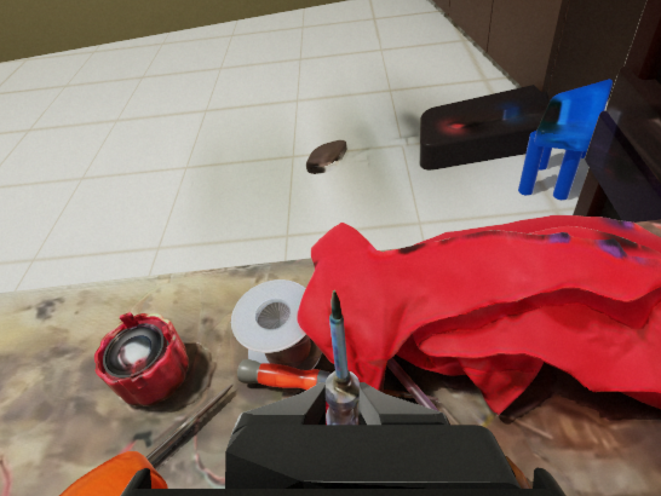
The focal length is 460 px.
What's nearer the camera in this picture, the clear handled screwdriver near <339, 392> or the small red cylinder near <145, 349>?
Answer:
the clear handled screwdriver
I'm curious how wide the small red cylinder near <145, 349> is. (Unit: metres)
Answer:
roughly 0.06 m
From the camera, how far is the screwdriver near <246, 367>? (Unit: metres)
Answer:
roughly 0.29 m
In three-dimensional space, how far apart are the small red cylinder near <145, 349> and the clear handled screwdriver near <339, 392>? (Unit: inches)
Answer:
roughly 6 in
